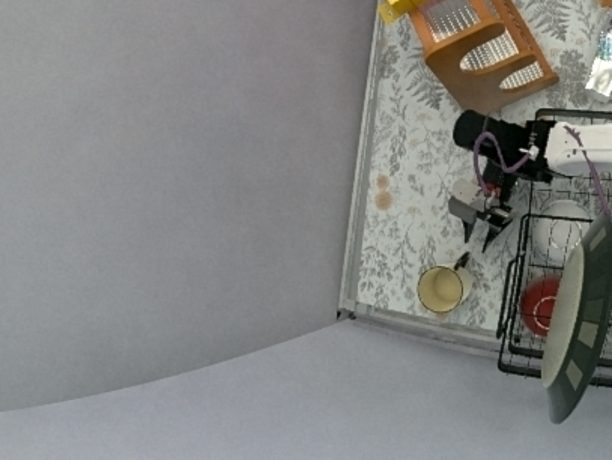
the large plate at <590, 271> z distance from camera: 26.0 centimetres
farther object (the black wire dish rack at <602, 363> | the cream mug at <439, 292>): the cream mug
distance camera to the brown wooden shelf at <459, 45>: 40.7 centimetres
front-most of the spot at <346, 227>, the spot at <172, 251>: the spot at <172, 251>
